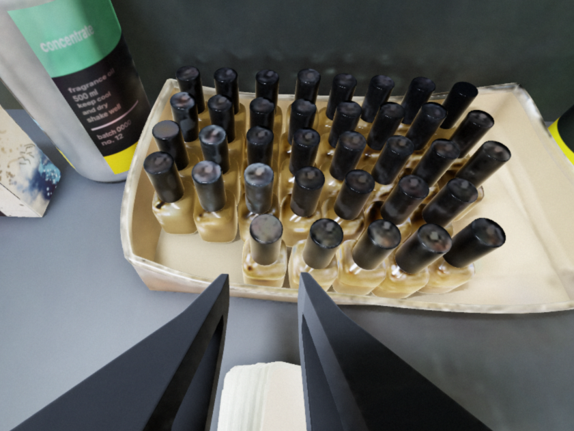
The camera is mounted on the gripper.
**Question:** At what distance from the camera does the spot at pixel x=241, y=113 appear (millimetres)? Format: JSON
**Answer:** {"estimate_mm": 219}

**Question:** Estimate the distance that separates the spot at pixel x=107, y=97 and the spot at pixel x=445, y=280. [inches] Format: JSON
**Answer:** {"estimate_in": 8.5}

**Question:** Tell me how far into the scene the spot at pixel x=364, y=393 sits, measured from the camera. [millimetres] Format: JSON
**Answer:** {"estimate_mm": 52}

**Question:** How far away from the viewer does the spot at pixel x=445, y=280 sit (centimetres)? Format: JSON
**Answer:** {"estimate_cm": 17.6}

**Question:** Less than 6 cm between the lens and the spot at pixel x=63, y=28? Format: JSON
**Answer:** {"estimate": false}

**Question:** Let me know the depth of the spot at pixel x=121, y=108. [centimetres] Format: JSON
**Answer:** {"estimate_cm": 17.8}

